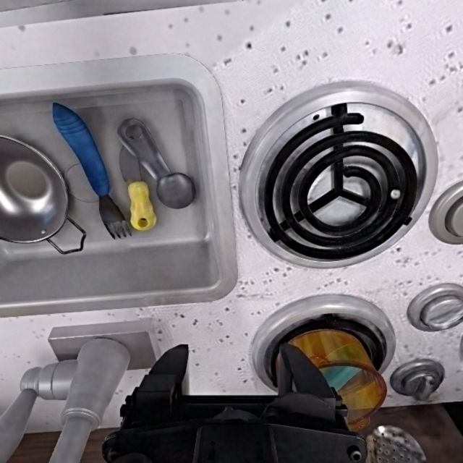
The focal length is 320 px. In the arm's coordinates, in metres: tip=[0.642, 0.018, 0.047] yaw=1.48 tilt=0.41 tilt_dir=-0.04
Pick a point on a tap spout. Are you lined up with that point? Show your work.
Tap spout: at (66, 448)
Where the gripper would land: (231, 274)
Gap right in the picture ≈ -0.110 m
Gap up in the picture ≈ -0.069 m
Picture right, in the arm's axes = (cos(yaw), sin(yaw)) = (cos(1.48), sin(1.48)) = (0.091, 0.996)
Picture up, in the arm's axes = (-sin(yaw), cos(yaw)) = (-0.996, 0.091)
Move = gap right × picture right + gap up × picture up = -0.110 × (0.091, 0.996) + (-0.069) × (-0.996, 0.091) = (0.059, -0.116) m
Target = tip + move = (0.642, 0.018) + (0.059, -0.116) = (0.701, -0.098) m
Distance to move = √(0.059² + (-0.116)²) = 0.130 m
Lined up (within 0.02 m)? 0.130 ≥ 0.02, so no
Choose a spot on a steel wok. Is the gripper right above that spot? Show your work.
Steel wok: at (24, 176)
Where the gripper would land: (231, 274)
Gap right in the picture ≈ -0.183 m
Gap up in the picture ≈ 0.060 m
Picture right, in the arm's axes = (cos(yaw), sin(yaw)) = (cos(1.48), sin(1.48)) = (0.091, 0.996)
Picture up, in the arm's axes = (-sin(yaw), cos(yaw)) = (-0.996, 0.091)
Move = gap right × picture right + gap up × picture up = -0.183 × (0.091, 0.996) + 0.060 × (-0.996, 0.091) = (-0.076, -0.177) m
Target = tip + move = (0.642, 0.018) + (-0.076, -0.177) = (0.566, -0.159) m
Distance to move = √((-0.076)² + (-0.177)²) = 0.193 m
Lined up (within 0.02 m)? 0.193 ≥ 0.02, so no
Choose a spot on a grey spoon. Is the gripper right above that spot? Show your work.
Grey spoon: at (142, 148)
Where the gripper would land: (231, 274)
Gap right in the picture ≈ -0.074 m
Gap up in the picture ≈ 0.087 m
Picture right, in the arm's axes = (cos(yaw), sin(yaw)) = (cos(1.48), sin(1.48)) = (0.091, 0.996)
Picture up, in the arm's axes = (-sin(yaw), cos(yaw)) = (-0.996, 0.091)
Move = gap right × picture right + gap up × picture up = -0.074 × (0.091, 0.996) + 0.087 × (-0.996, 0.091) = (-0.093, -0.066) m
Target = tip + move = (0.642, 0.018) + (-0.093, -0.066) = (0.549, -0.048) m
Distance to move = √((-0.093)² + (-0.066)²) = 0.114 m
Lined up (within 0.02 m)? 0.114 ≥ 0.02, so no
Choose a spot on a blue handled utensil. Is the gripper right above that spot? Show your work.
Blue handled utensil: at (95, 166)
Where the gripper would land: (231, 274)
Gap right in the picture ≈ -0.117 m
Gap up in the picture ≈ 0.071 m
Picture right, in the arm's axes = (cos(yaw), sin(yaw)) = (cos(1.48), sin(1.48)) = (0.091, 0.996)
Picture up, in the arm's axes = (-sin(yaw), cos(yaw)) = (-0.996, 0.091)
Move = gap right × picture right + gap up × picture up = -0.117 × (0.091, 0.996) + 0.071 × (-0.996, 0.091) = (-0.081, -0.110) m
Target = tip + move = (0.642, 0.018) + (-0.081, -0.110) = (0.561, -0.092) m
Distance to move = √((-0.081)² + (-0.110)²) = 0.137 m
Lined up (within 0.02 m)? 0.137 ≥ 0.02, so no
